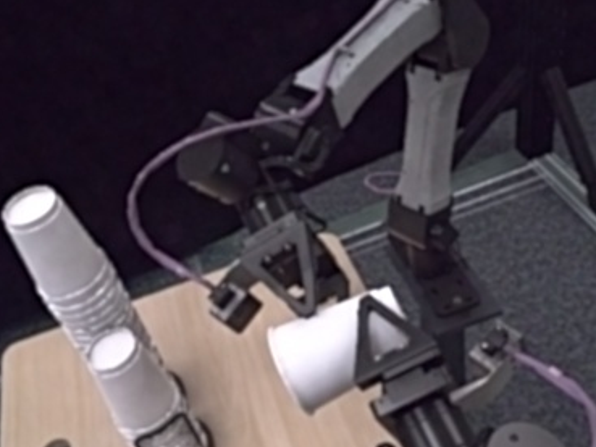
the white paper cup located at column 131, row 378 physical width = 7.3 centimetres
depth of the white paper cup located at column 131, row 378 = 77.6 centimetres
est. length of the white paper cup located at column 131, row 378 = 12.9 centimetres
